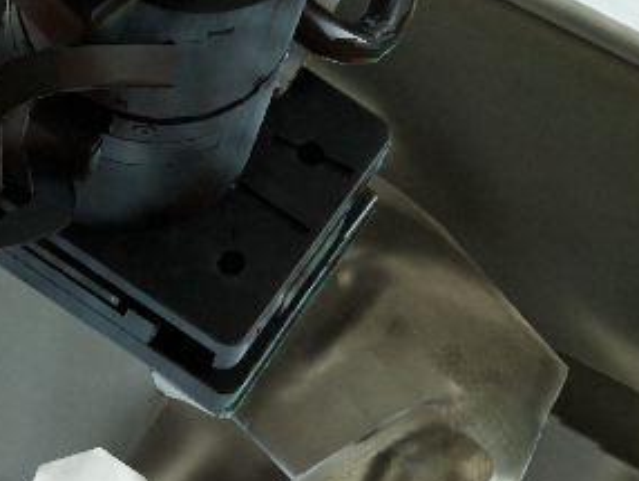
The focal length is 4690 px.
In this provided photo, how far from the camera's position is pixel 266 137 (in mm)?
984

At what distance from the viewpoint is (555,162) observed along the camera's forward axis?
123.5cm

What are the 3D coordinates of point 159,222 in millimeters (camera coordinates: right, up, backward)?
(-33, 4, -968)

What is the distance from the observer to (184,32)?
2.900 feet

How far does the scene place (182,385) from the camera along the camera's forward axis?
0.989m

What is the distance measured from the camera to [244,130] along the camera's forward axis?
94.6cm

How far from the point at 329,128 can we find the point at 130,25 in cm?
11.1

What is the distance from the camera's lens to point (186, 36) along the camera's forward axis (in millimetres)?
886

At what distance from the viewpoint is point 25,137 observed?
939mm

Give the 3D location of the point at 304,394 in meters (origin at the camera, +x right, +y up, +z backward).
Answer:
(-0.004, -0.041, -1.242)

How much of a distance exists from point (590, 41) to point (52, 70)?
34.5 centimetres

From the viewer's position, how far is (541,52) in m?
1.209

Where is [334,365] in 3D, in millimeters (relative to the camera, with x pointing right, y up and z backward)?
(4, -33, -1242)

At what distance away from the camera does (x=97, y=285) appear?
975mm
